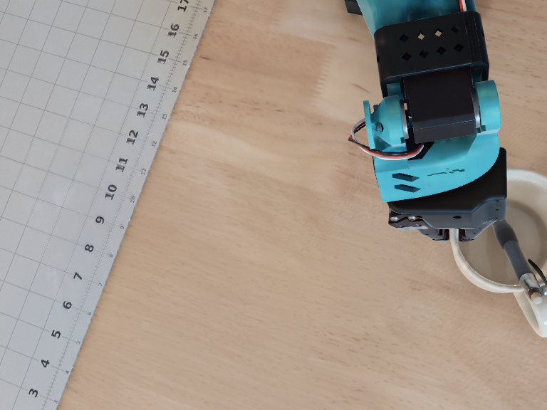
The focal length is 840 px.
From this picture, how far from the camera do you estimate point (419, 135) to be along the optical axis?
1.337ft

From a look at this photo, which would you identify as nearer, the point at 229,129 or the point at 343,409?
the point at 343,409

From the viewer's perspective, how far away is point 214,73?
72.8 centimetres

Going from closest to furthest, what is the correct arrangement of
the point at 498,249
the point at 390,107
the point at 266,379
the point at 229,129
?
the point at 390,107 < the point at 498,249 < the point at 266,379 < the point at 229,129

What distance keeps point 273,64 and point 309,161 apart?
0.092 metres

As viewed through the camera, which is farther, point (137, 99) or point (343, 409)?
point (137, 99)

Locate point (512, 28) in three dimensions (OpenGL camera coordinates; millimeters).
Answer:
(193, 143, -683)

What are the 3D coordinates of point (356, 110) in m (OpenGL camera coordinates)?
(0.068, 0.078, -0.695)

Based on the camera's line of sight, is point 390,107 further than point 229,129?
No

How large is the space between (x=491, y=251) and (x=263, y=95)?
0.231 m

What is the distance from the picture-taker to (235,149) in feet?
2.327

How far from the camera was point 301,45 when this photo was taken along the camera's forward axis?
2.352 ft

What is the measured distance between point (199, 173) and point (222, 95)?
0.070 m

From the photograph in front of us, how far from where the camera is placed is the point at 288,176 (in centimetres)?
69.5

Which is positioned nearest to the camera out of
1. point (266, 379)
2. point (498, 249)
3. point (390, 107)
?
point (390, 107)

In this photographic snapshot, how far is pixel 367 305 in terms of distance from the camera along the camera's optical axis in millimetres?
660

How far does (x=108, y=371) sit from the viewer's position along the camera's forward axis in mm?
691

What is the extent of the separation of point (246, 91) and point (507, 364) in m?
0.306

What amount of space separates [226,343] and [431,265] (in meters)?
0.173

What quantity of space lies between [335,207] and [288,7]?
0.182m

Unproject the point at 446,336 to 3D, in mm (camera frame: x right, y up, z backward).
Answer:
(132, -100, -643)

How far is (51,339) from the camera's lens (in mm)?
704

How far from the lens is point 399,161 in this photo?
429 millimetres
